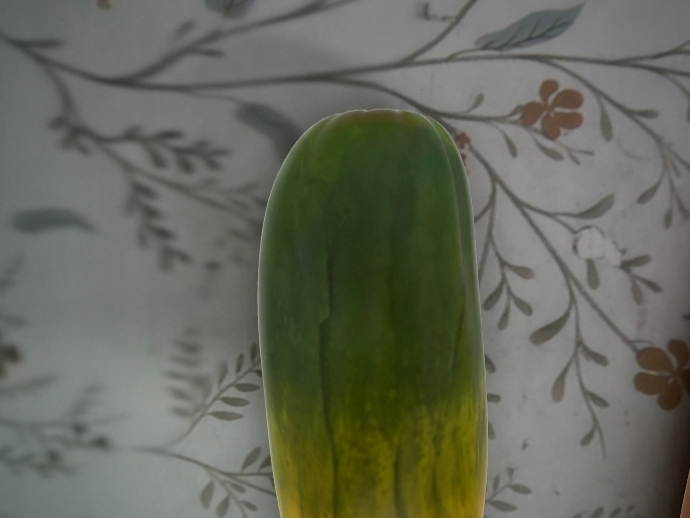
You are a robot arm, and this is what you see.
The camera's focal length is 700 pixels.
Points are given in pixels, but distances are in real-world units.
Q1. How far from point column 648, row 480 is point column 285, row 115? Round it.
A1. Roughly 5 in

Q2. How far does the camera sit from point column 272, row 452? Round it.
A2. Roughly 6 in

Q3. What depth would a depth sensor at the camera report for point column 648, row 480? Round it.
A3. Roughly 7 in

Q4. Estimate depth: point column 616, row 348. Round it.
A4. Roughly 7 in

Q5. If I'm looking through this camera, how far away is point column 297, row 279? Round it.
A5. Roughly 6 in

